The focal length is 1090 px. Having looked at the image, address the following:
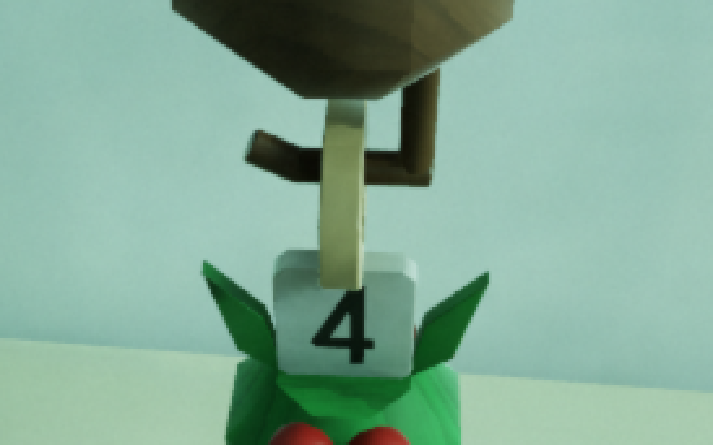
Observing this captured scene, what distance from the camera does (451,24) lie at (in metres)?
0.11

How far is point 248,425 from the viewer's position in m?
0.16

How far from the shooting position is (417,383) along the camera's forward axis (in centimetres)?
16.3

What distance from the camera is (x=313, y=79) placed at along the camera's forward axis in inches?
4.42

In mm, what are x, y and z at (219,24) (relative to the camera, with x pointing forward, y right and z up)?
(111, -14, 20)

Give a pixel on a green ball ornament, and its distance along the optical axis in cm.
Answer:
(318, 404), 15.8 cm

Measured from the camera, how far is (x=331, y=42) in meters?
0.11

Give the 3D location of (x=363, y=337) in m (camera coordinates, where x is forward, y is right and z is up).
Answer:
(0.156, 0.001, -0.017)

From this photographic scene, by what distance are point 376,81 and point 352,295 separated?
0.150 ft

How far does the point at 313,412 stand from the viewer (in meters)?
0.16

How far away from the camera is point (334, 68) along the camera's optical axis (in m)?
0.11

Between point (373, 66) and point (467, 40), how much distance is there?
11mm

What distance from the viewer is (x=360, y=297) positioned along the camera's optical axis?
15.1cm

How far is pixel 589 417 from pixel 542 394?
2.0cm

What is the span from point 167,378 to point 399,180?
306 millimetres
